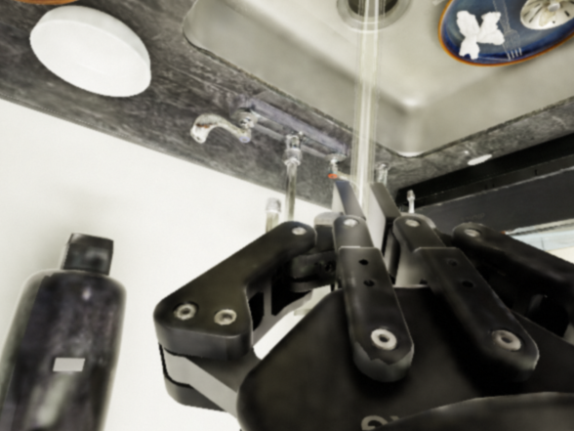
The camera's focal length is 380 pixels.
How far does the camera sit from the crumpled paper napkin at (x=489, y=34)? Roughly is fine.
Answer:
24 in
How far does the camera sit from the white bowl at (x=115, y=65)? Roughly is fine.
Answer:
21 in
How far does the camera sit from the sink strainer at (x=562, y=3)? Roughly is fine.
Answer:
21 in
How far does the camera sit from the faucet handle at (x=199, y=133)? Roughly is fine.
Answer:
21 in
How far does the camera sit from the spot at (x=149, y=379)? Roughly is fine.
Answer:
21 in
How far does the camera sit from the spot at (x=333, y=31)? Roughly is fine.
Answer:
26 in
I'd like the distance from the camera to the spot at (x=421, y=107). Roughly is fine.
Answer:
32 in
How far is the spot at (x=291, y=23) from me, looking through this camera? Roughly is fine.
Answer:
25 in
